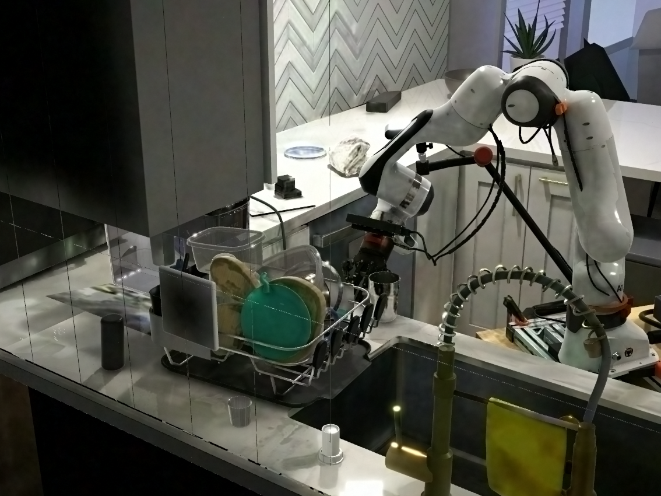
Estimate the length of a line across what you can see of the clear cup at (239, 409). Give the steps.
Real size ≈ 5.7 cm
Edge pixels: (239, 396), (239, 427)
Size in the image = 427 − 396 = 31 px
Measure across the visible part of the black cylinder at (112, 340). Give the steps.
Real size ≈ 11.4 cm
Edge pixels: (112, 314), (113, 370)
Size in the image = √((113 − 112)² + (370 − 314)²) = 56 px
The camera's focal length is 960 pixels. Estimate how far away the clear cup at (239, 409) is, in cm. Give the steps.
Distance = focal length × real size / size in the image = 960 × 5.7 / 31 = 176.5 cm
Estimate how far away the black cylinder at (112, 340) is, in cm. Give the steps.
Distance = focal length × real size / size in the image = 960 × 11.4 / 56 = 195.4 cm
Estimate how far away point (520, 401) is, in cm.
190.4
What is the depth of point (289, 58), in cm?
355.5
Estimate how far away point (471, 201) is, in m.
3.537
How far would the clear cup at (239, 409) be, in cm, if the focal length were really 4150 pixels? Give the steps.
Distance = focal length × real size / size in the image = 4150 × 5.7 / 31 = 763.1 cm
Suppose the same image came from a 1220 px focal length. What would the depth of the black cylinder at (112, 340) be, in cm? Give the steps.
Distance = focal length × real size / size in the image = 1220 × 11.4 / 56 = 248.4 cm
